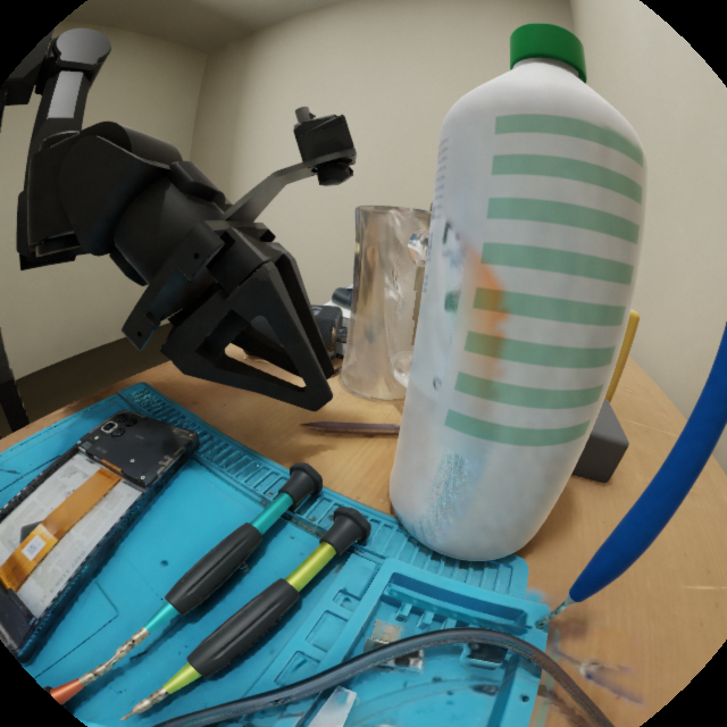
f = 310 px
### What's the distance from my viewpoint to the white plastic bottle near x=479, y=376? Round it.
3 inches

### What is the distance between the white plastic bottle near x=479, y=376 and the opened black phone near x=133, y=442, measured point to point? Round it.
7 inches

### is point x=483, y=80 nearer to camera compared to the opened black phone near x=133, y=442
Answer yes or no.
No

### How far away from the viewer does point x=575, y=512 sit? Round it.
5 inches

### Which one is less deep in the scene, point x=459, y=177 or point x=483, y=545?
Point x=459, y=177

### Tell me how far into the scene point x=618, y=509 sits, measured from the camera. Round it.
5 inches

